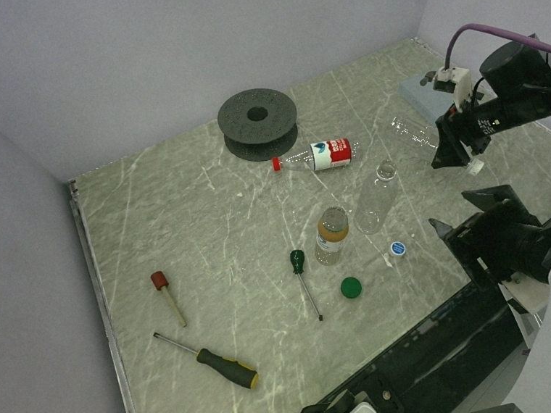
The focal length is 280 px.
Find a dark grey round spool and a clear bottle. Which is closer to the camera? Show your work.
Dark grey round spool: pixel (260, 117), depth ≈ 75.8 cm
Clear bottle: pixel (373, 210), depth ≈ 51.8 cm
Depths: 51.8 < 75.8
Answer: clear bottle
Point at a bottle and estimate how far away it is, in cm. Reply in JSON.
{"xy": [328, 253], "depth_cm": 50.9}
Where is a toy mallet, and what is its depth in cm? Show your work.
Location: (158, 277)
Opposite edges: (155, 272), (185, 326)
Size in the image = √((185 − 155)² + (326 − 272)²) = 62 px
Real size ≈ 12.0 cm
Depth = focal length × real size ÷ size in the image = 280 × 12.0 ÷ 62 = 54.2 cm
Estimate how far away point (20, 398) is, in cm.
32.9
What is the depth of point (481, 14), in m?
0.82
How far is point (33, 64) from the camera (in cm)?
52.2
